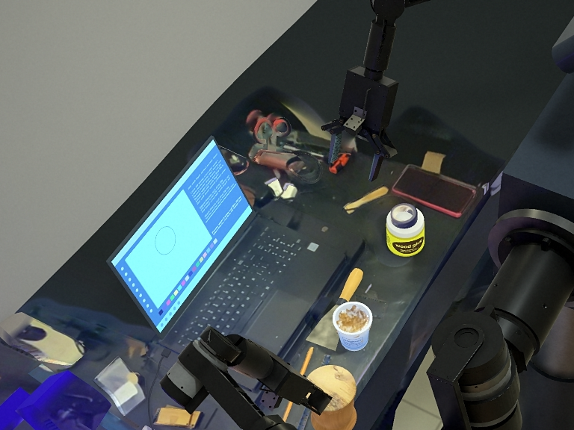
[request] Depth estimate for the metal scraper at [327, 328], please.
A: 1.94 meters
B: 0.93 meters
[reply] A
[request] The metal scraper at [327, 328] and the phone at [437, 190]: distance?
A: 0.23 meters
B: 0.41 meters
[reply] B
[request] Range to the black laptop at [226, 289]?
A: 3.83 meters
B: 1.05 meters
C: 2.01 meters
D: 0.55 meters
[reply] C
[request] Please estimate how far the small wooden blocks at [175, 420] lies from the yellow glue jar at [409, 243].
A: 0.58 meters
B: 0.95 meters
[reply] A
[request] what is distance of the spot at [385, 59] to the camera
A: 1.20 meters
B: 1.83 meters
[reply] B
